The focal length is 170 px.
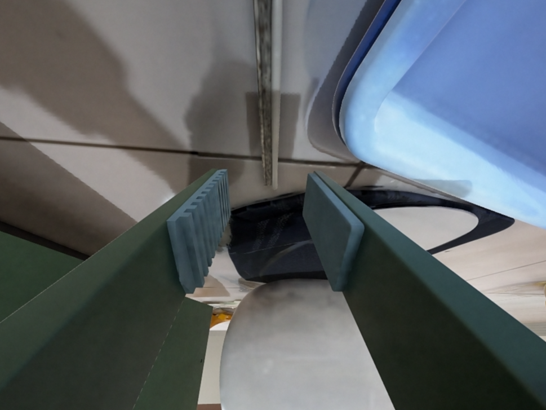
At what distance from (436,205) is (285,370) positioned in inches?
8.81

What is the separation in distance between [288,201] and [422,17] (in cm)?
11.6

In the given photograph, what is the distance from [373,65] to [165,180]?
13.9 cm

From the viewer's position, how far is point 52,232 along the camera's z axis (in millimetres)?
186

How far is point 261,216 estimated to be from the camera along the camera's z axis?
0.515 feet

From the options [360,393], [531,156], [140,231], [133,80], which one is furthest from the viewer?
[360,393]

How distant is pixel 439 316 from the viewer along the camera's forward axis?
2.3cm

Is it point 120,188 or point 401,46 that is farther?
point 120,188

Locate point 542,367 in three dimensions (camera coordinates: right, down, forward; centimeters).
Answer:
(2.5, 1.5, 1.7)

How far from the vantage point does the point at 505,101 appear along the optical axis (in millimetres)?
77

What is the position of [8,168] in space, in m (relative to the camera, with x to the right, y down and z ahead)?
(-0.190, -0.026, 0.113)

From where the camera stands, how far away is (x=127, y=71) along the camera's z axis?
0.074 m

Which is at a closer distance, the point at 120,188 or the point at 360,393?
the point at 120,188

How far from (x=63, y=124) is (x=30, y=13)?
0.165ft

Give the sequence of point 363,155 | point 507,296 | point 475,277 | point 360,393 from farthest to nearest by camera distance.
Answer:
point 507,296
point 475,277
point 360,393
point 363,155

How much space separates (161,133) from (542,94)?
0.180 m

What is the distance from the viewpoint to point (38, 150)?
0.103m

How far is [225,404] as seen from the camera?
8.15 inches

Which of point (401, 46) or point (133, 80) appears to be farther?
point (133, 80)

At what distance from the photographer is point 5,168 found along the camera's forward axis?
0.371 feet

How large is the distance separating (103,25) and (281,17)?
0.069m

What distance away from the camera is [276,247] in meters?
0.213

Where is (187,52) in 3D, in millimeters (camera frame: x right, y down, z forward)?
(-37, -65, 70)
